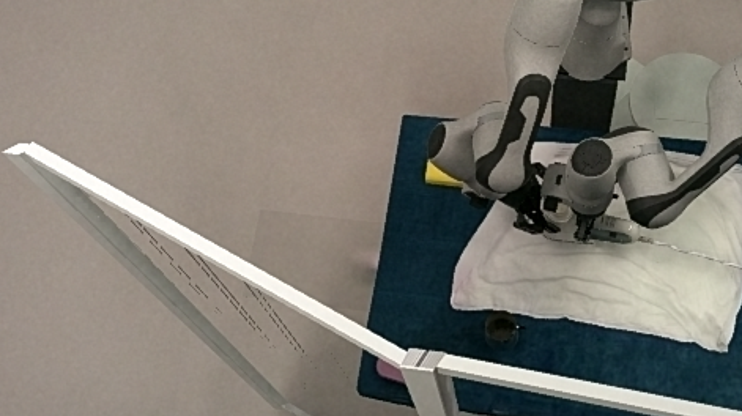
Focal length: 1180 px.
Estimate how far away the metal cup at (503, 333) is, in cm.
226.9
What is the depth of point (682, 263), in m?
2.38
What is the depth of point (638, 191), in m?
2.04
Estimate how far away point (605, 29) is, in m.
2.38
